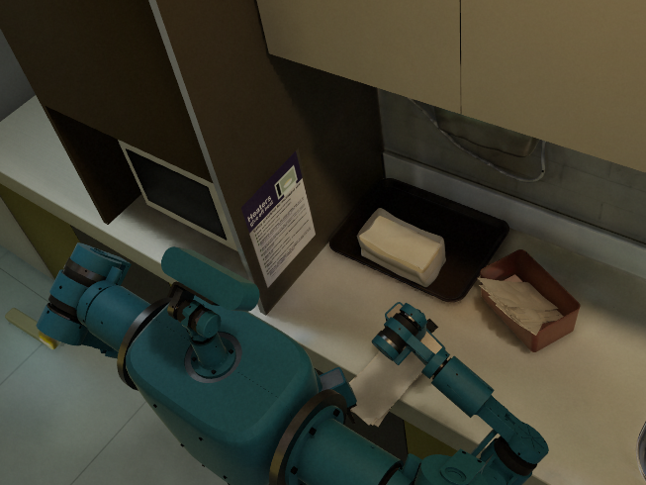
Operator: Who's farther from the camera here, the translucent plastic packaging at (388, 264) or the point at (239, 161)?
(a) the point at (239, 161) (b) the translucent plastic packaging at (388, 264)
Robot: b
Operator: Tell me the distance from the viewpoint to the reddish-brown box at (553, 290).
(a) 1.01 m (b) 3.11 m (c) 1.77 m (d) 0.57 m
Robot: c
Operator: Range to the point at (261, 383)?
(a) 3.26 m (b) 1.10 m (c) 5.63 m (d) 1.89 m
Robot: b
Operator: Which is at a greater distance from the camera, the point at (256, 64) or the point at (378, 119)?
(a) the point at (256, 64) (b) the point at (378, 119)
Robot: b
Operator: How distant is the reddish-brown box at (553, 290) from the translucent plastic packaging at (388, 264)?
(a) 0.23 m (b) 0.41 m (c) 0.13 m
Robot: b
